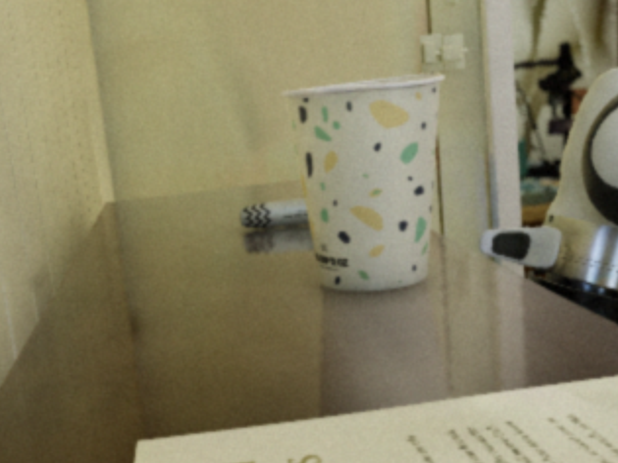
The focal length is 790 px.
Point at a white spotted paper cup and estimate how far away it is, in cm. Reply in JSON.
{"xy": [360, 163], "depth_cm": 40.6}
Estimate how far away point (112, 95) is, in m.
1.348
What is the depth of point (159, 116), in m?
1.358
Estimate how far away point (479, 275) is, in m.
0.436
